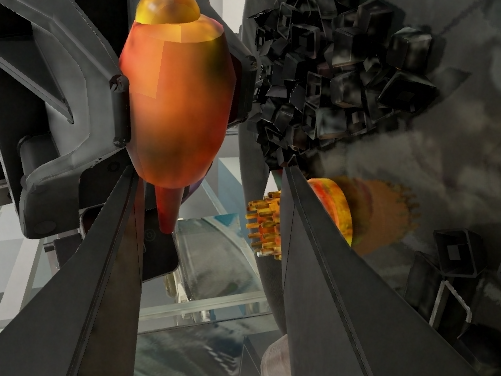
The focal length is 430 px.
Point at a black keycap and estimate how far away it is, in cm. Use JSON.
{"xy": [464, 261], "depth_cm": 16.7}
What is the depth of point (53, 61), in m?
0.102
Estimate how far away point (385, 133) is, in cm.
21.2
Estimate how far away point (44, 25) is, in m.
0.083
